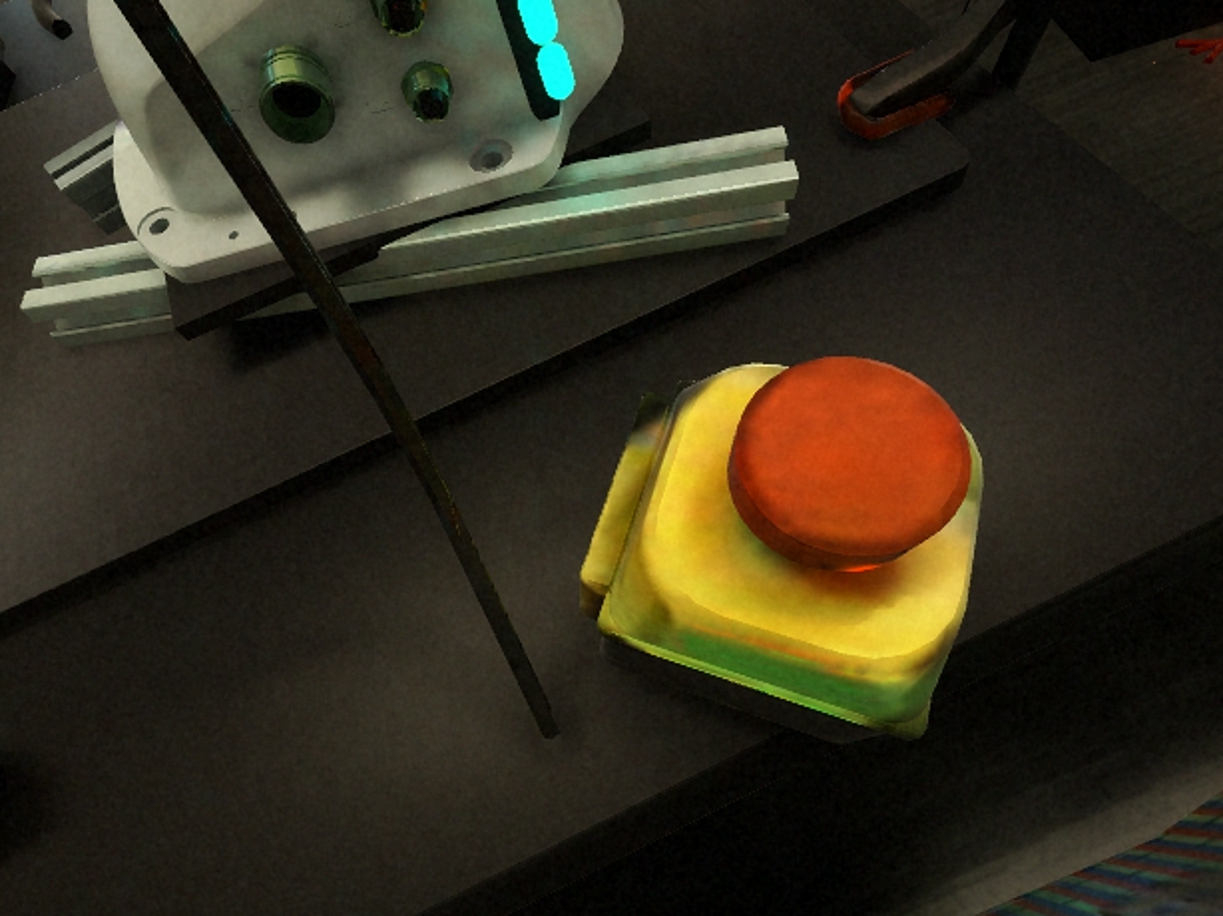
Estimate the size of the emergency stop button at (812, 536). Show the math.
Physical span ~ 8.4 cm
Opposite edges: (615, 471), (967, 588)
Span in pixels = sqrt((967 - 615)**2 + (588 - 471)**2) = 371 px
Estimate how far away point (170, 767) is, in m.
0.226
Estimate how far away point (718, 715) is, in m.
0.204
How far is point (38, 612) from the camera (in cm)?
25.7
